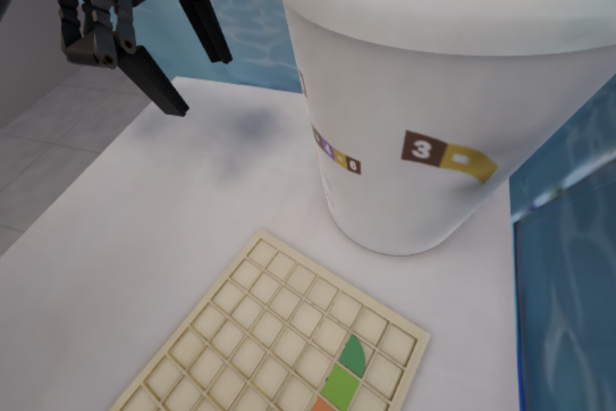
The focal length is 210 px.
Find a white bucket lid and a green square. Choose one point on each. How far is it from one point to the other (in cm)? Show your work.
White bucket lid: at (408, 15), depth ≈ 6.1 cm
Green square: at (339, 389), depth ≈ 19.1 cm
Gap across the image ≈ 21.1 cm
Depth gap = 19.1 − 6.1 = 13.0 cm
Total distance = √(gap across the image² + depth gap²) = √(21.1² + 13.0²) = 24.8 cm
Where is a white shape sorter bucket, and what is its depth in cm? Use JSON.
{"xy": [433, 123], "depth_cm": 8.8}
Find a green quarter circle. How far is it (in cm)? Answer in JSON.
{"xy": [356, 360], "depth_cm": 20.0}
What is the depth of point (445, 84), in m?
0.074
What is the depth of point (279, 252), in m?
0.255
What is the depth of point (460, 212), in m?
0.160
